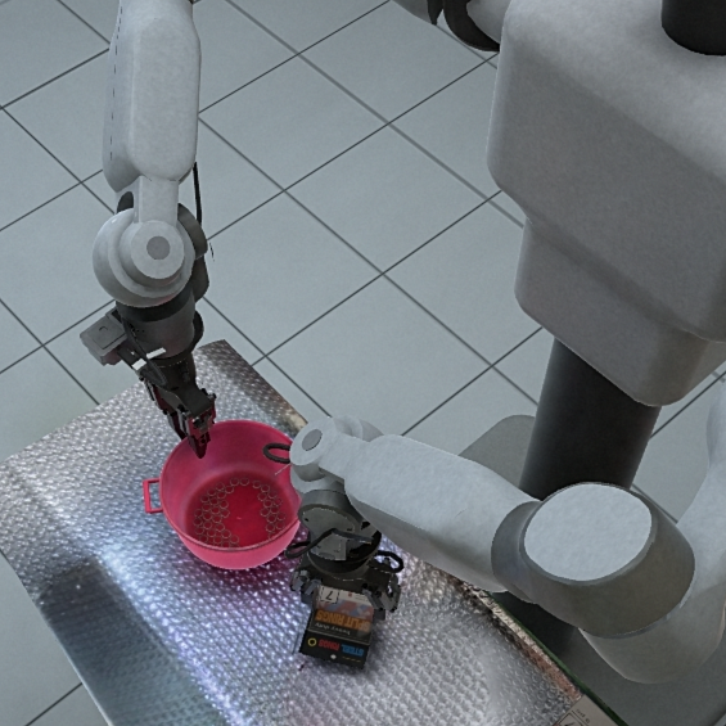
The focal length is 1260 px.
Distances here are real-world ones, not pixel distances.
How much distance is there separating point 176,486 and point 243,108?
1.638m

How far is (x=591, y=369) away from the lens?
4.162 ft

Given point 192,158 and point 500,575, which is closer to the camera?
point 500,575

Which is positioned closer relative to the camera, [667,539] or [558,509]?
[667,539]

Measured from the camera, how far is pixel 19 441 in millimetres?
2361

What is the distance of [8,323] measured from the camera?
99.38 inches

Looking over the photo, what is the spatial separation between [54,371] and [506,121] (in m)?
1.568

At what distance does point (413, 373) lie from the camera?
2.471m

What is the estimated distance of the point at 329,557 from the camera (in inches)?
45.26

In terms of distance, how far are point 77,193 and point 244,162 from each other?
37.2cm

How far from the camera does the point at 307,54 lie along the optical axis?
300.8 centimetres

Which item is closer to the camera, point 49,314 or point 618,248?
point 618,248

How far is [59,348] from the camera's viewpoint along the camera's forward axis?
248.9 cm

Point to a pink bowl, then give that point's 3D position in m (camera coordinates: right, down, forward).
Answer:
(195,476), at (-0.195, 0.132, 1.461)

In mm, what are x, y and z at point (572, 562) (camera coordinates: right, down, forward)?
(133, 127, 803)

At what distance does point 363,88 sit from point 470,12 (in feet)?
6.139

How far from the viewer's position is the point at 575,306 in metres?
1.200

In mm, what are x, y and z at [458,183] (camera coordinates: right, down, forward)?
(208, -394, 2772)
